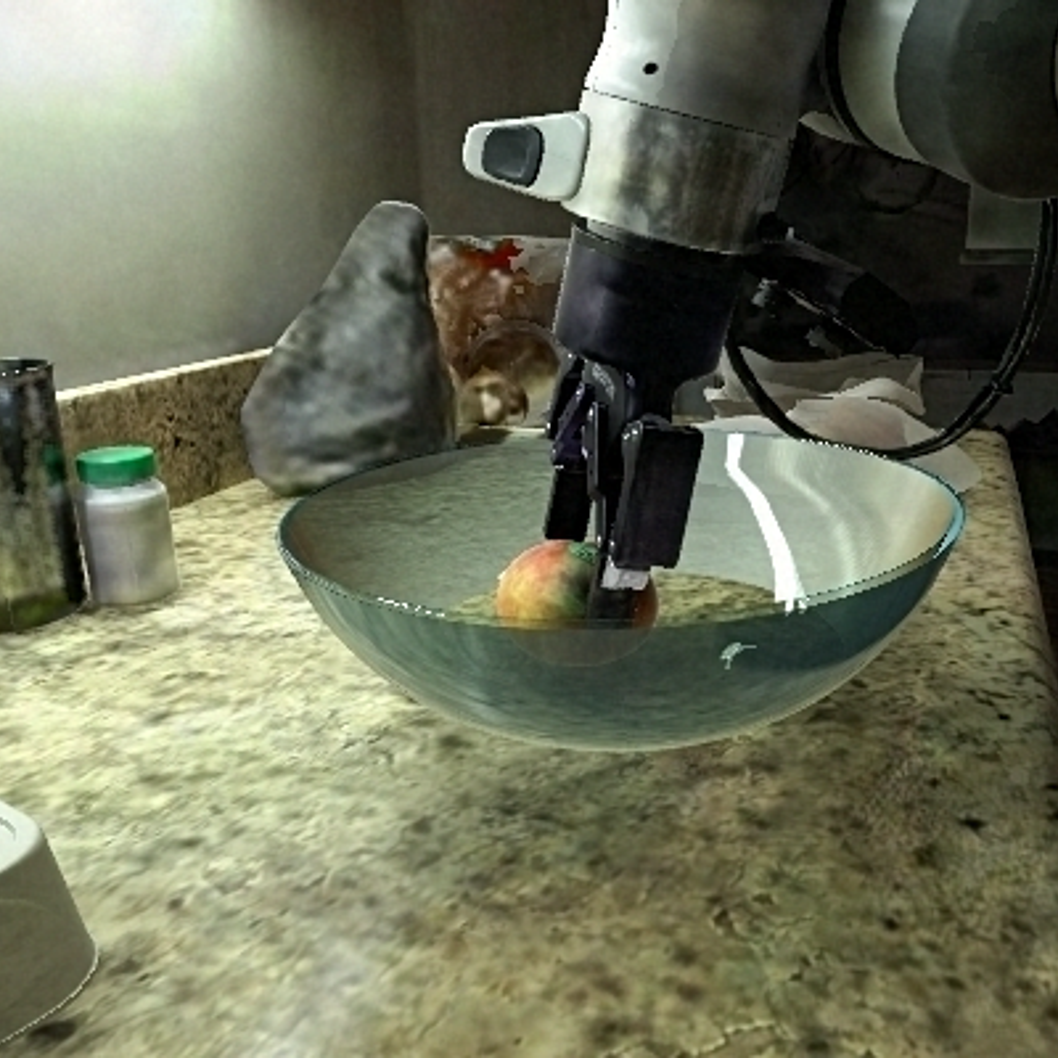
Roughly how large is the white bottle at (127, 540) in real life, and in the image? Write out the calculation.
Physical size ≈ 7.2 cm
Endpoints: (119, 484), (137, 605)
Size in the image = √((137 - 119)² + (605 - 484)²) = 122 px
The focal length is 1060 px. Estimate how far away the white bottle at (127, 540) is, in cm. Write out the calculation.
Distance = focal length · physical size / size in the image = 1060 · 7.2 / 122 = 62.6 cm
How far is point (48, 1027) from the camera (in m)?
0.30
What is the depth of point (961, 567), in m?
0.69
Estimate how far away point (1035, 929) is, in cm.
34.4
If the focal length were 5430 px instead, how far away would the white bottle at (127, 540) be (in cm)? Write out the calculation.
Distance = focal length · physical size / size in the image = 5430 · 7.2 / 122 = 320.5 cm
